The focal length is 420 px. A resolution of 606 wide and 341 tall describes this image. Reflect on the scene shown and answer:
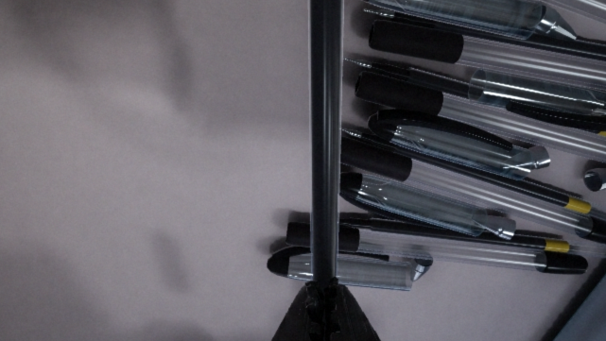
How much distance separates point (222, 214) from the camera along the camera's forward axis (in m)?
0.17

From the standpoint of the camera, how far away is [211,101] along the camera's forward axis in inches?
5.88

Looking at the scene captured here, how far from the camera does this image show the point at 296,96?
5.81 inches

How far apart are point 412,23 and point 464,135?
41mm

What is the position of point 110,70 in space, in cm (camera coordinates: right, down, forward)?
(-6.6, -3.4, 14.5)

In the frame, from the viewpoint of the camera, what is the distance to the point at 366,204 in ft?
0.52

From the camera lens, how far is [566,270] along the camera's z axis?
168mm

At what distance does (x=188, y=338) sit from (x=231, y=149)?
0.342ft

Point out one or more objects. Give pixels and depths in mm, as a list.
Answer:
- black ink refill (324, 102): 69 mm

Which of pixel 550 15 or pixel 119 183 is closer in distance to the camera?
pixel 550 15

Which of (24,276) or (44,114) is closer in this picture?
(44,114)

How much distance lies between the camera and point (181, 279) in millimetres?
188

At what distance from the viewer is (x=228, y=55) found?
0.464 feet

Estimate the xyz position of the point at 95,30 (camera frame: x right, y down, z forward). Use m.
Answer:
(-0.068, -0.046, 0.139)

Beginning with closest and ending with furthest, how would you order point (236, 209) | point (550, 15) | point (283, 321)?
point (283, 321)
point (550, 15)
point (236, 209)

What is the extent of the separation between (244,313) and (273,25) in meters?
0.13

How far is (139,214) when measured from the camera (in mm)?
173

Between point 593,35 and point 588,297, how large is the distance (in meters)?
0.11
